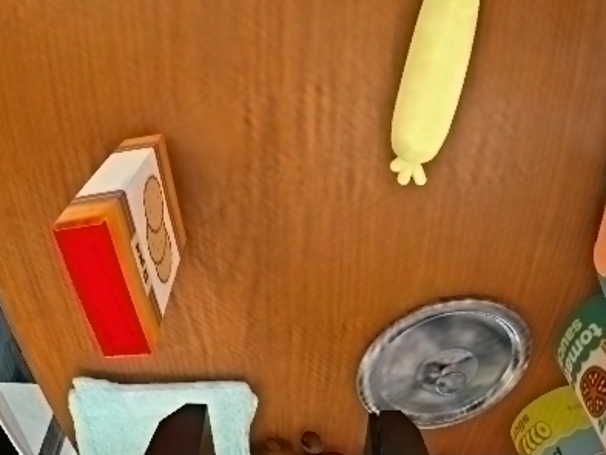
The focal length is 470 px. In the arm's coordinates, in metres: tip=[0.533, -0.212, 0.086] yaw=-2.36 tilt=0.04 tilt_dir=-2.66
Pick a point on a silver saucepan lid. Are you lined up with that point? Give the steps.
Silver saucepan lid: at (438, 341)
Going straight down, the gripper lands at: (282, 254)
Offset right in the image ~ 0.079 m
Offset up in the image ~ -0.052 m
Image right, in the arm's axes = (cos(yaw), sin(yaw)) = (cos(-2.36), sin(-2.36)) = (-0.710, -0.704)
Image up, in the arm's axes = (-sin(yaw), cos(yaw)) = (0.704, -0.710)
Move = offset right * image right + offset up * image up = 0.079 * (-0.710, -0.704) + (-0.052) * (0.704, -0.710) = (-0.093, -0.019) m
New position = tip + move = (0.533, -0.212) + (-0.093, -0.019) = (0.440, -0.231) m
Distance to move = sqrt((-0.093)**2 + (-0.019)**2) = 0.095 m
Lined up (within 0.02 m)? 0.095 >= 0.02, so no
